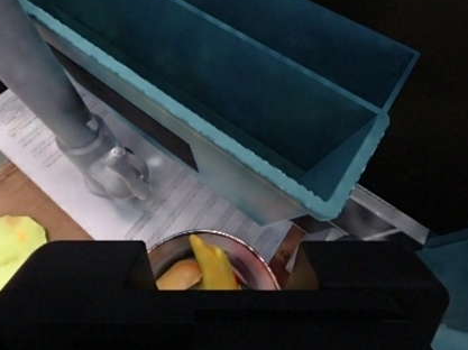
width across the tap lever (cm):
3
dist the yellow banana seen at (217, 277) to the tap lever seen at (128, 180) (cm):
9
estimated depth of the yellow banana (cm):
14
